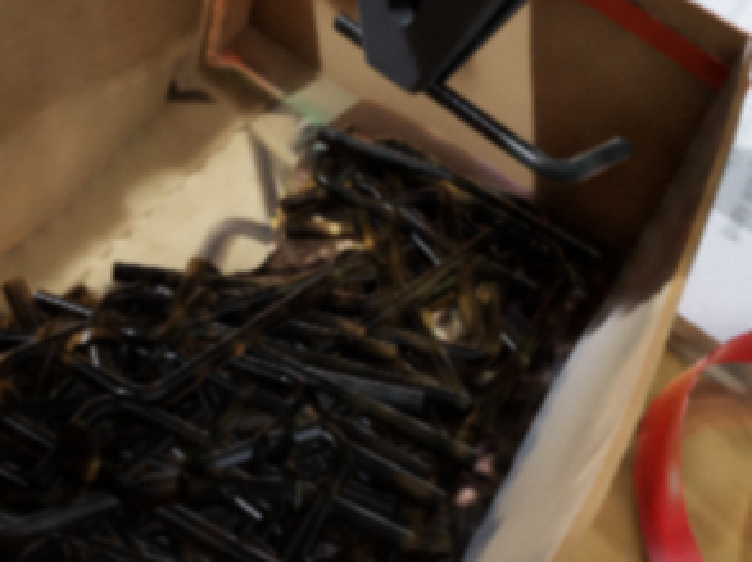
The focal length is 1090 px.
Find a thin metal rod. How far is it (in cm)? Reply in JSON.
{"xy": [427, 168], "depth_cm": 26.7}
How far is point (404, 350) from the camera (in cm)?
22.8
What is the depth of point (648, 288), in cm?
19.8
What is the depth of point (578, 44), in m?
0.255
